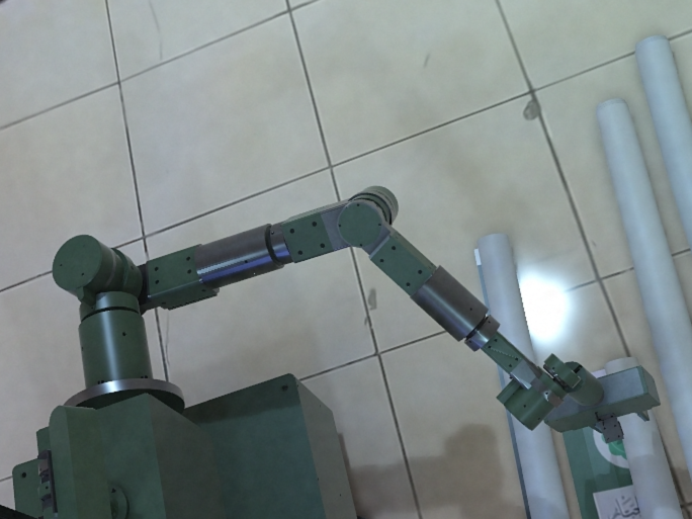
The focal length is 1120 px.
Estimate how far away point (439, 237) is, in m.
2.04
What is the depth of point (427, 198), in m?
2.08
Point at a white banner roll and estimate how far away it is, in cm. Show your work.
Pixel: (635, 219)
Edge pixels: (640, 294), (679, 284)
Apparent size = √((679 − 640)² + (294 − 284)²) = 40 px
Physical size ≈ 6.3 cm
Depth = focal length × physical size ÷ apparent size = 1120 × 6.3 ÷ 40 = 176.4 cm
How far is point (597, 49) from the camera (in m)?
2.08
